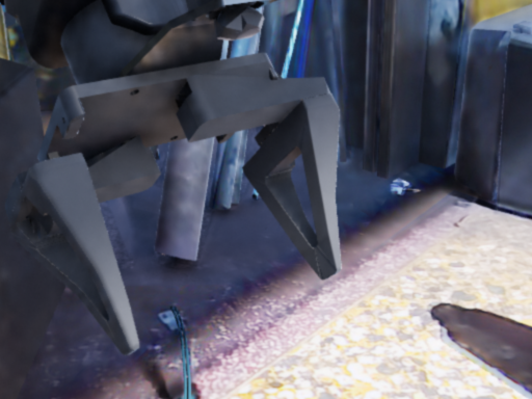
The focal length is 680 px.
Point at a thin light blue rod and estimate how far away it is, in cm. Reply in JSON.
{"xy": [292, 44], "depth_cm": 91.7}
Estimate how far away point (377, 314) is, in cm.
64.4
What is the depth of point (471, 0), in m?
0.864
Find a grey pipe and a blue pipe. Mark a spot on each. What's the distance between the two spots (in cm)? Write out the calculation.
Grey pipe: pixel (187, 225), depth ≈ 72.1 cm
Blue pipe: pixel (221, 194), depth ≈ 85.7 cm
Offset across the image ≈ 5.5 cm
Depth offset = 85.7 − 72.1 = 13.6 cm
Straight-line distance = √(offset across the image² + depth offset²) = √(5.5² + 13.6²) = 14.7 cm
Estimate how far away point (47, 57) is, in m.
0.329
